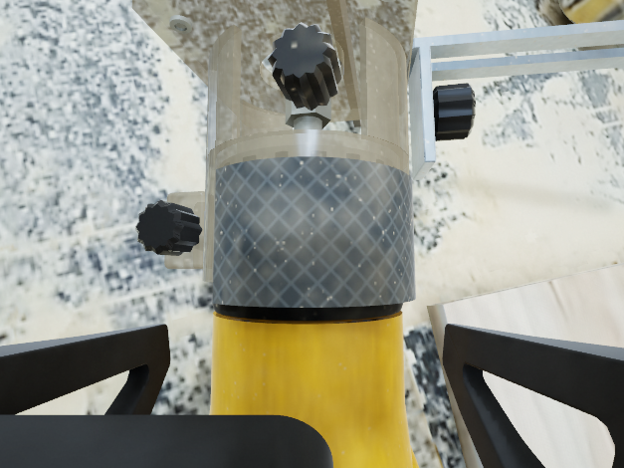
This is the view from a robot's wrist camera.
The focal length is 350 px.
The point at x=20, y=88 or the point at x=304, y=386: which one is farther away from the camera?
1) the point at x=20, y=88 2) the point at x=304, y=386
1)

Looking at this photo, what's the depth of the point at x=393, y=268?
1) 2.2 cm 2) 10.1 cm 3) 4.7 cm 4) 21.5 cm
2)

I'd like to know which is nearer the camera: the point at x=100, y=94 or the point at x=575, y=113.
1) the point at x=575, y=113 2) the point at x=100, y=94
2)

